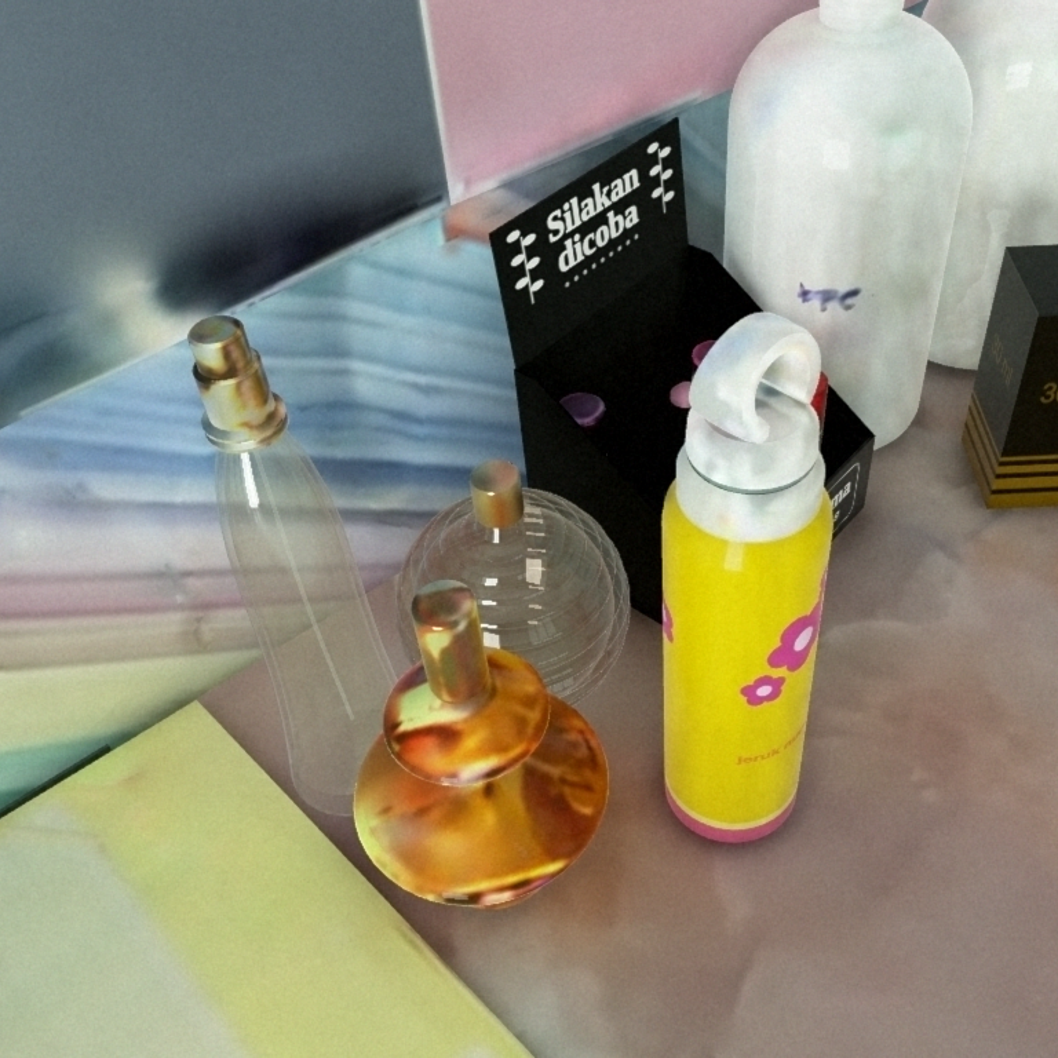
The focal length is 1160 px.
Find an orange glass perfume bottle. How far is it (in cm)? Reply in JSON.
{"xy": [510, 745], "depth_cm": 32.9}
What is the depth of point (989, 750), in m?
0.426
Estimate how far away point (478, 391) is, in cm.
47.5
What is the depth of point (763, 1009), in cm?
36.2
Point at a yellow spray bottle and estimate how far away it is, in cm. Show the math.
Position in the image: (714, 601)
Opposite edges: (664, 641), (816, 648)
Apparent span = √((816 - 664)² + (648 - 641)²) = 152 px
True span ≈ 4.5 cm
Distance = focal length × true span / apparent span = 1160 × 4.5 / 152 = 34.3 cm
